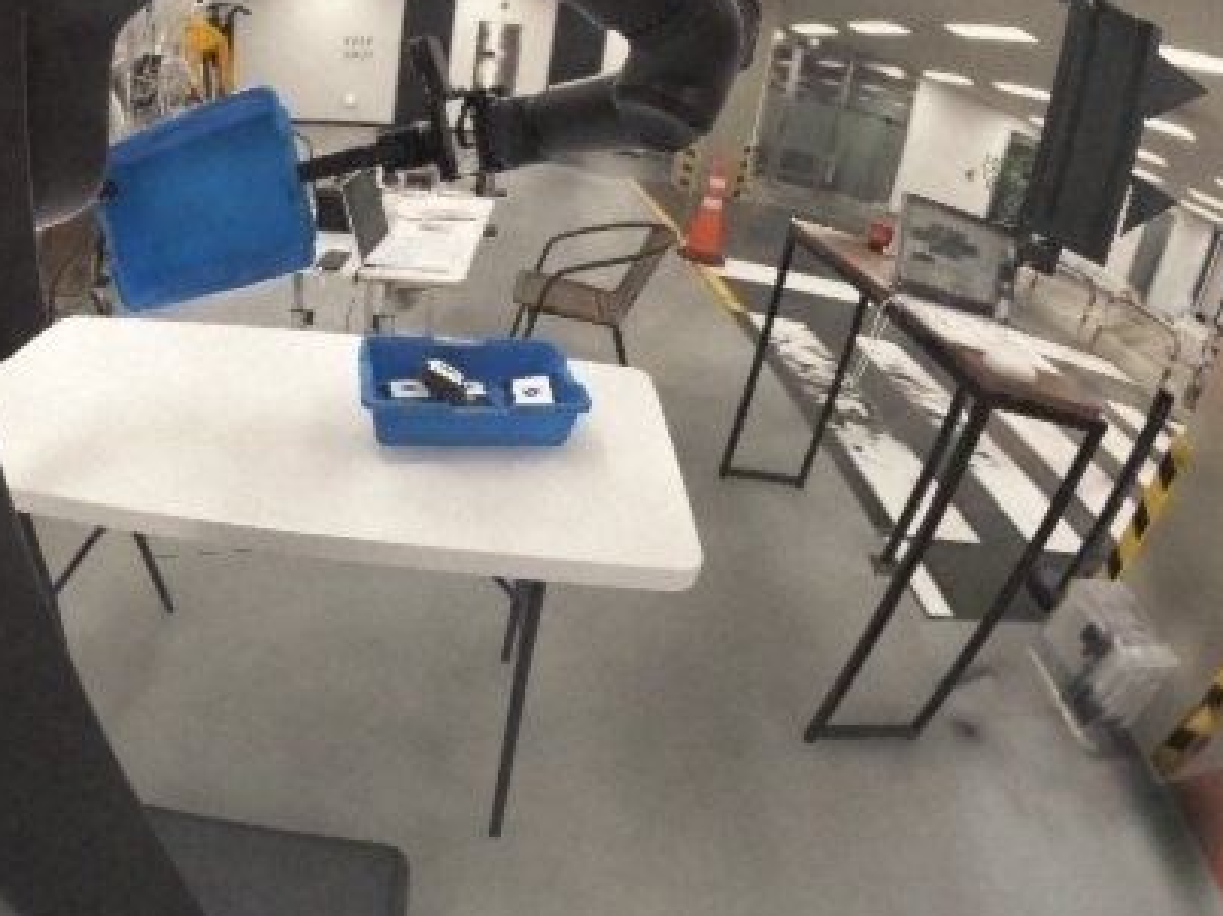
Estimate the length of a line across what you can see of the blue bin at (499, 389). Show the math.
True size ≈ 31.5 cm
Edges: (361, 389), (584, 389)
Size in pixels = 584 - 361 = 223 px
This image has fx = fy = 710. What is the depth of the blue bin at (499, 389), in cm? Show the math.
Depth = focal length · true size / size in pixels = 710 · 31.5 / 223 = 100.3 cm
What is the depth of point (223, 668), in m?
1.533
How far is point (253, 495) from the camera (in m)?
0.839
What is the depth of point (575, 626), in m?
1.810
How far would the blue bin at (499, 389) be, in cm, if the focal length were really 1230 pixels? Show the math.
Depth = focal length · true size / size in pixels = 1230 · 31.5 / 223 = 173.7 cm
